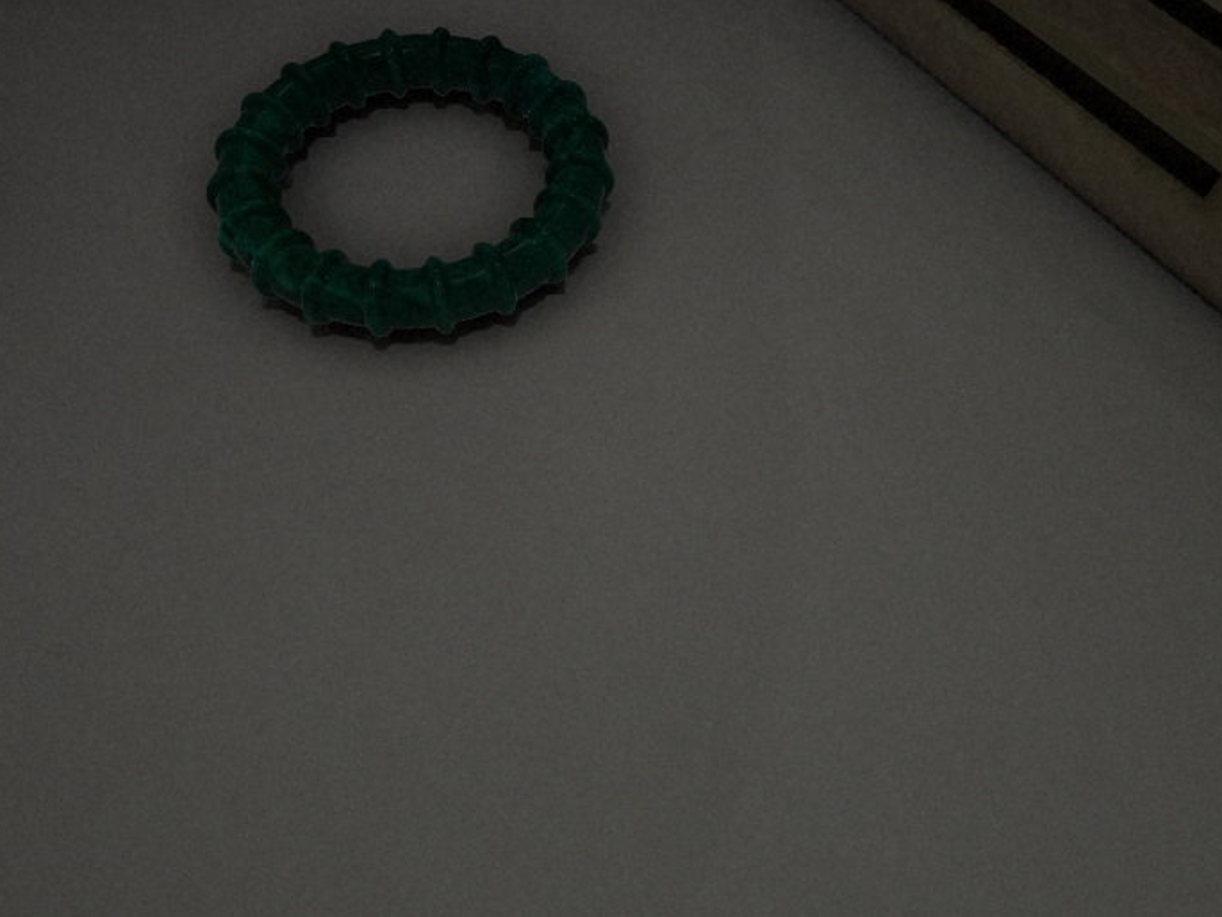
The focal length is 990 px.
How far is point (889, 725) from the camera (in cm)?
11.7
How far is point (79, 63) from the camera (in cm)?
18.1
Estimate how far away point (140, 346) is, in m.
0.15
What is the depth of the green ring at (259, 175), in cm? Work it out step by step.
Actual size ≈ 6.2 cm
Opposite edges: (205, 192), (611, 170)
Apparent size = √((611 - 205)² + (192 - 170)²) = 407 px
Depth = focal length × actual size / apparent size = 990 × 6.2 / 407 = 15.1 cm
